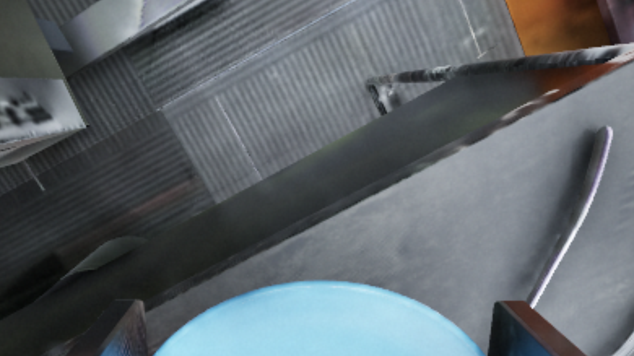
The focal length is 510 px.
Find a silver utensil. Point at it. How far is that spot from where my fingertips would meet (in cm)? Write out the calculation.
Where the fingertips would meet: pixel (315, 316), depth ≈ 13.9 cm
Silver utensil: pixel (597, 156), depth ≈ 18.7 cm
Ahead = object depth - fingertip depth = 18.7 - 13.9 = 4.8 cm
Right of the fingertips ≈ 10.5 cm
Down from the fingertips ≈ -5.2 cm
Distance = √(ahead² + right² + down²) = √(4.8² + 10.5² + (-5.2)²) = 12.7 cm
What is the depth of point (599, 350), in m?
0.22
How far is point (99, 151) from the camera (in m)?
0.94
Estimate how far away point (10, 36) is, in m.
0.57
